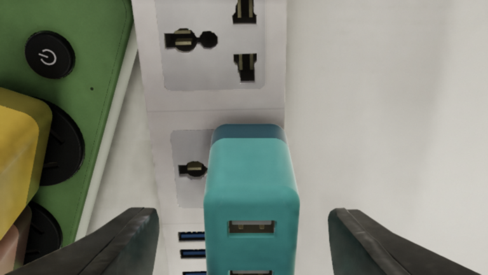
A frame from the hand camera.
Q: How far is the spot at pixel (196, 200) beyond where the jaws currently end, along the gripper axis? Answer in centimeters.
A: Roughly 3.6 centimeters.
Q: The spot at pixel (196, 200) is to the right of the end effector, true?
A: nope
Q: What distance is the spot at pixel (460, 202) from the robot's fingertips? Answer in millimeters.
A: About 130 millimeters from the spot at pixel (460, 202).
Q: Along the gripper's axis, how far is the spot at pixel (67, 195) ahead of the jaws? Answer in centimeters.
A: 3.7 centimeters or so.
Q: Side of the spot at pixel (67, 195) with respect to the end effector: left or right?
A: Pretty sure it's left.
